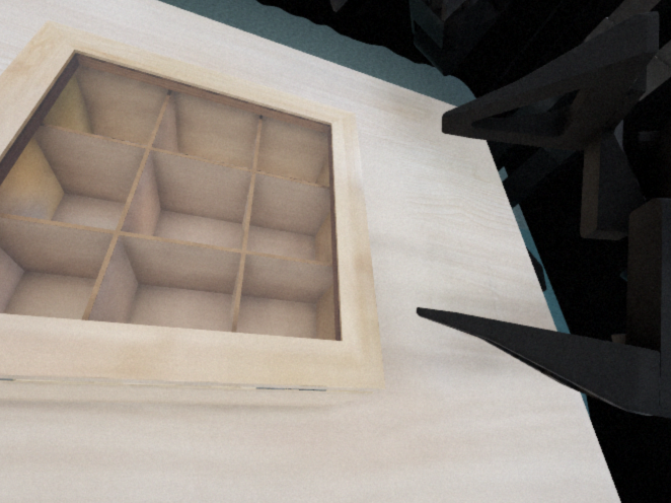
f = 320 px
Question: What's the depth to point (11, 39)?
Answer: 30.3 cm

Question: Which is farther from the spot the photo was taken from, point (407, 238) or point (311, 465)?
Answer: point (407, 238)

Question: From this vantage point, how far off is point (157, 353)?
Answer: 13.6 cm

